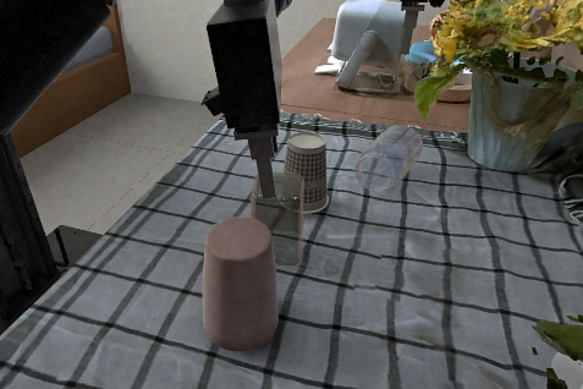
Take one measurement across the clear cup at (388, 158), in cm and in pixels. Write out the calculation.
Actual span: about 6.7 cm
Endpoints: (372, 142), (405, 175)
Apparent span = sqrt((405 - 372)^2 + (175 - 142)^2) = 47 px
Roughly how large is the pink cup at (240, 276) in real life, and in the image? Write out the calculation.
Actual span: about 12.6 cm
Endpoints: (240, 216), (240, 352)
Apparent span = 352 - 216 = 136 px
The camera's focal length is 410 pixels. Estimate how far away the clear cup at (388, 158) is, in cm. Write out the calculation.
Depth = focal length * actual span / apparent span = 410 * 6.7 / 47 = 58.4 cm
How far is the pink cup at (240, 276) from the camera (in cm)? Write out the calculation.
Depth = focal length * actual span / apparent span = 410 * 12.6 / 136 = 38.0 cm
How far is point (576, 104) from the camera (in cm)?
50.8
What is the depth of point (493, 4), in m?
0.57
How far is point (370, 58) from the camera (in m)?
0.92
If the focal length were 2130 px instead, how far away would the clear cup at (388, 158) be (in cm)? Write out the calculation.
Depth = focal length * actual span / apparent span = 2130 * 6.7 / 47 = 303.6 cm
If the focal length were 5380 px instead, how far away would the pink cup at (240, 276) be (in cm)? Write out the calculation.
Depth = focal length * actual span / apparent span = 5380 * 12.6 / 136 = 498.4 cm
